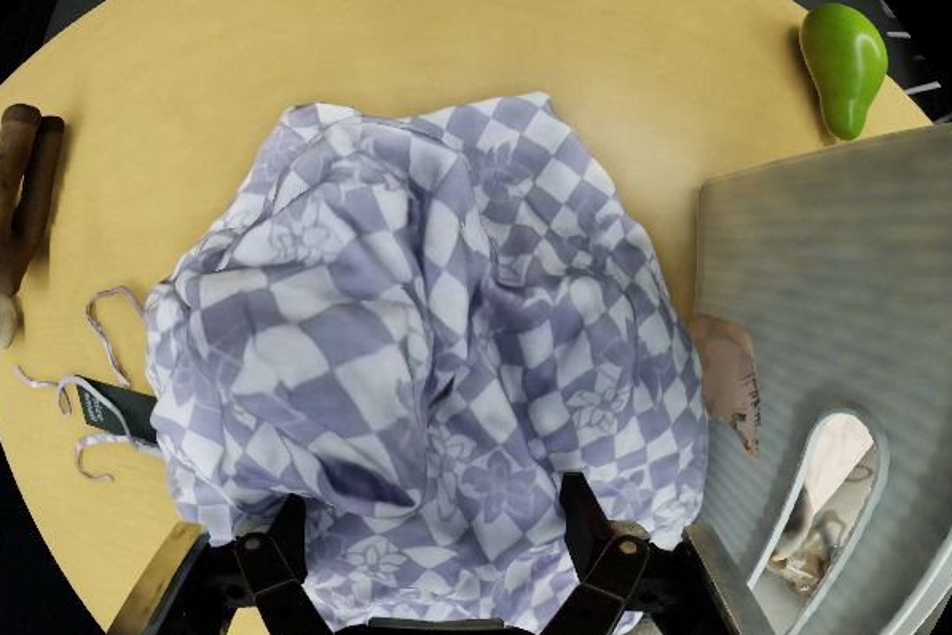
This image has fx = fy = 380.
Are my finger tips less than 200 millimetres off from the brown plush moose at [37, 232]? No.
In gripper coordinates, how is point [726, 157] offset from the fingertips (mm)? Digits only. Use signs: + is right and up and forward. 152, 146, 48
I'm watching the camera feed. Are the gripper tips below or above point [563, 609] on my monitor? Above.
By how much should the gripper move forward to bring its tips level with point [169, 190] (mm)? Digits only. 46
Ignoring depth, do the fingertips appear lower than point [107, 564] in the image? No.
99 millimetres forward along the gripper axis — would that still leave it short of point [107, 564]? No.
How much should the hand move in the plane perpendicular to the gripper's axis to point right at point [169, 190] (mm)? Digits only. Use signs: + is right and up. -148, 128
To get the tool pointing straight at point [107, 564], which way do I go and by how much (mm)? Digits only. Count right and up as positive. -343, -182
